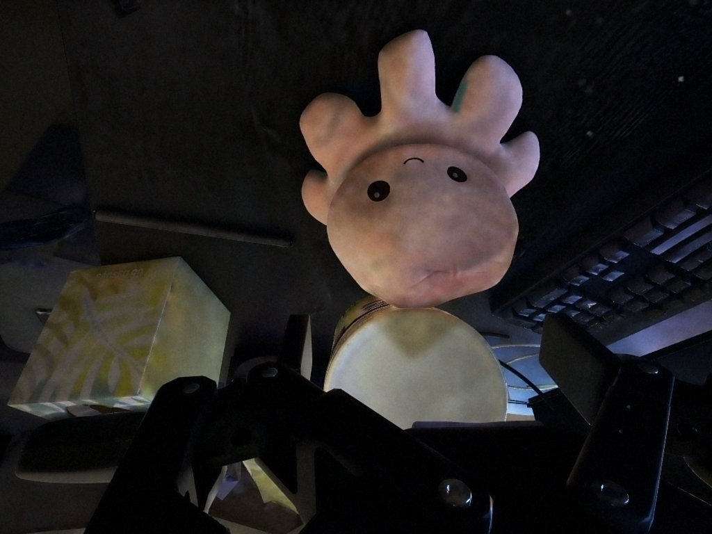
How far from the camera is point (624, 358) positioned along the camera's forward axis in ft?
0.413

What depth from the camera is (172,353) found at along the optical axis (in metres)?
0.352

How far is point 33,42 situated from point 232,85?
1.014m

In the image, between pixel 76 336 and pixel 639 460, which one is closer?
pixel 639 460

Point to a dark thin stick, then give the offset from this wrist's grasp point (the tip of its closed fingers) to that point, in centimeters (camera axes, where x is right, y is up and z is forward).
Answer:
(255, 238), offset (-11.2, 4.6, 18.6)

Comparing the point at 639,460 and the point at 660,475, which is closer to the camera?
the point at 639,460

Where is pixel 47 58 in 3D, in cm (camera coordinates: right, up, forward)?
(-71.0, 47.9, 95.8)

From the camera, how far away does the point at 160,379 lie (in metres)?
0.332

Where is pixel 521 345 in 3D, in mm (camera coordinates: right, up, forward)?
(213, -102, 538)

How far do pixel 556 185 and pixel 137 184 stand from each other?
32.0 centimetres

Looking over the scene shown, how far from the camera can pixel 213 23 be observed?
222 millimetres

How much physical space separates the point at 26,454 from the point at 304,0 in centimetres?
39.4

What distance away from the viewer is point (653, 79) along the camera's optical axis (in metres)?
0.253

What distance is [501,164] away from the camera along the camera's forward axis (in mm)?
257

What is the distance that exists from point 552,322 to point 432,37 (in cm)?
17.0

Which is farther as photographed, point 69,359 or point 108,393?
point 69,359

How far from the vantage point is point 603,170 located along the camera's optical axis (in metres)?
0.311

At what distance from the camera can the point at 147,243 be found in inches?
14.53
